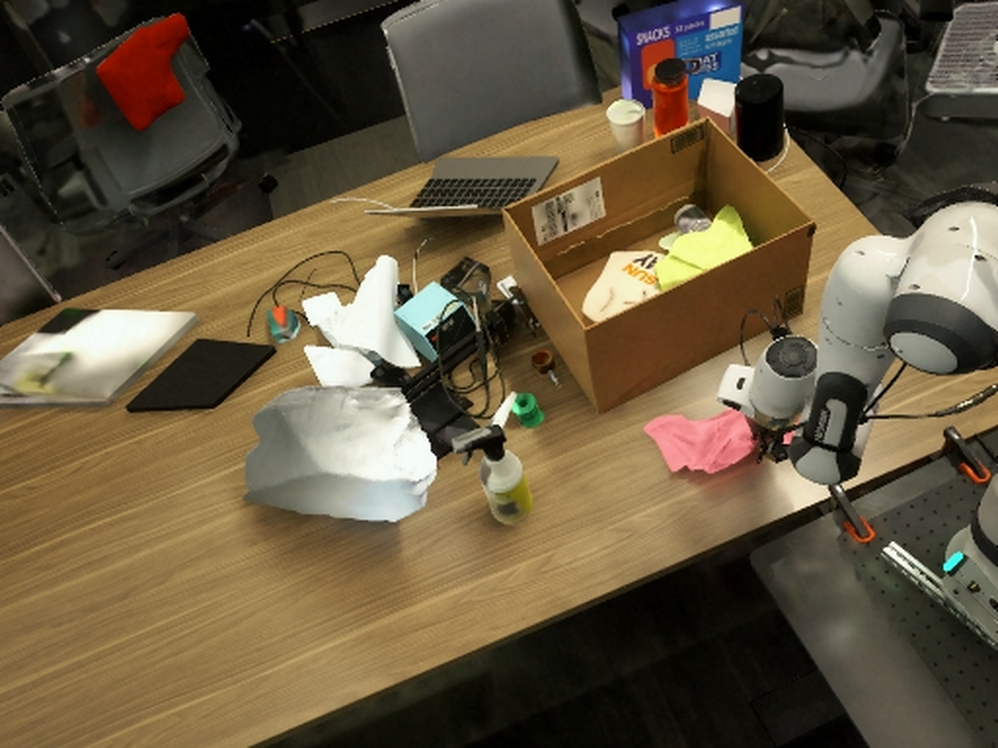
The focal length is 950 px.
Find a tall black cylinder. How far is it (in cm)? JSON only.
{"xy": [761, 133], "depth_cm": 210.1}
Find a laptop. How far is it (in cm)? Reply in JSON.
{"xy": [445, 191], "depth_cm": 226.2}
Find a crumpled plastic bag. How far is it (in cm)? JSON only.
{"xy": [314, 452], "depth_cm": 160.6}
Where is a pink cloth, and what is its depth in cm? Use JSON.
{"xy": [685, 441], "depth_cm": 174.7}
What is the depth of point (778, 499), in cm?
166.1
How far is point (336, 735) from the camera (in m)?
2.253
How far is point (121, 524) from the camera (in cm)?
188.0
